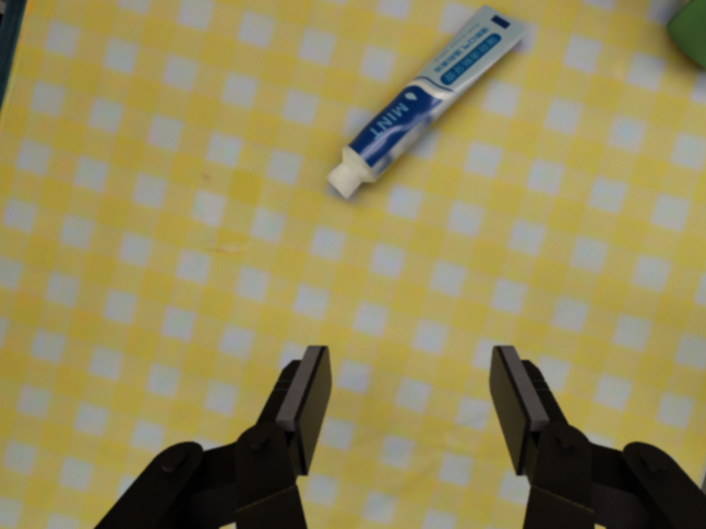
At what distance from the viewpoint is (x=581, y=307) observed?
0.280 meters

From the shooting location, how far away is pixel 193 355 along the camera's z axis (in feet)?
1.145

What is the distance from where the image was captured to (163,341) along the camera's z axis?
0.354 m

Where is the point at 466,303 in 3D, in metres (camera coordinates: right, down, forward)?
(0.103, 0.034, 0.299)

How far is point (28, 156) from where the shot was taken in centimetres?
36.9

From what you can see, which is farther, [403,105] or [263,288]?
[263,288]

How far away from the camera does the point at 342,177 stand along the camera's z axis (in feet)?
0.930

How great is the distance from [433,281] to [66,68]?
0.375 m

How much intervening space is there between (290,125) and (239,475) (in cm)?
28.9

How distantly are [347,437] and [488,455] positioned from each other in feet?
0.413

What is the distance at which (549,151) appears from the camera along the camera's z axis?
0.279 m

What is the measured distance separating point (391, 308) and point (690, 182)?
27.5cm

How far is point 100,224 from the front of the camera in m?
0.359

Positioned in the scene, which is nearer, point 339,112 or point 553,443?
point 553,443

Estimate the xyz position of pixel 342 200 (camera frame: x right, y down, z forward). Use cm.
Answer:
(-0.4, -5.6, 31.6)

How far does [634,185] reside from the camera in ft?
0.873

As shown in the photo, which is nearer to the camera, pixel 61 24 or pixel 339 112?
pixel 339 112
